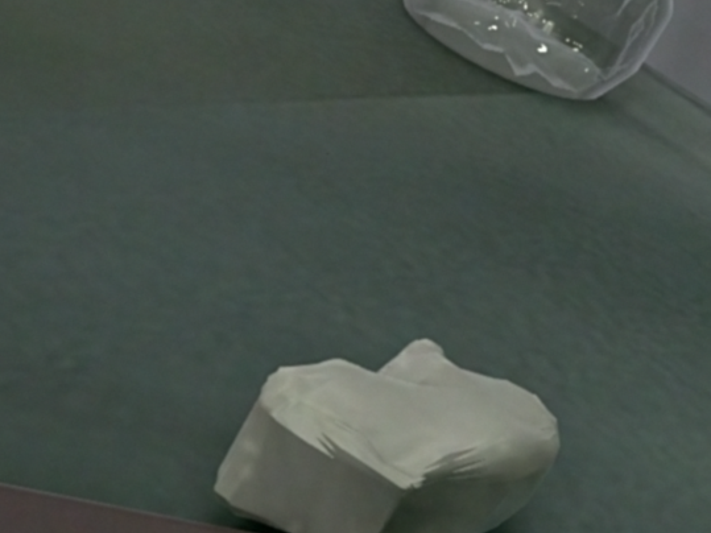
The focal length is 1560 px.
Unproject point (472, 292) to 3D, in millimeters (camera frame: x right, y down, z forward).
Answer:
(18, 4, 244)

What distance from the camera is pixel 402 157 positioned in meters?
0.280

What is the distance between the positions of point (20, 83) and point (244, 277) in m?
0.052

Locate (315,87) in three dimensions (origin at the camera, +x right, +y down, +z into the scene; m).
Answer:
(-0.007, -0.033, 0.292)

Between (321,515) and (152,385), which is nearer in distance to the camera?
(321,515)

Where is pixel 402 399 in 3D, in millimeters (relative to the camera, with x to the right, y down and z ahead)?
(5, 14, 164)

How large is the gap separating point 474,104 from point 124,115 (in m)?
0.097

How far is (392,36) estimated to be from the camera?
338 mm

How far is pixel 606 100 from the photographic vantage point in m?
0.363

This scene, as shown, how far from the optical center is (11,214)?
205mm

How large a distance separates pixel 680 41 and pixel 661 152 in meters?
0.091

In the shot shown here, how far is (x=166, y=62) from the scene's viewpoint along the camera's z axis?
272mm

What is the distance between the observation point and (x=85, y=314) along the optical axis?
7.55 inches

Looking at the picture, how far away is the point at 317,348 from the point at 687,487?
0.182ft

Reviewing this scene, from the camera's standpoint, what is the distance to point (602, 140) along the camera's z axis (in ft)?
1.102

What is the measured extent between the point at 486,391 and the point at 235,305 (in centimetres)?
4.7

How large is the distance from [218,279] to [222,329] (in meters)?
0.013

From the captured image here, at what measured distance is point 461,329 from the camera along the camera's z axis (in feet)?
0.758

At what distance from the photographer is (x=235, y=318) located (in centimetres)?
20.6
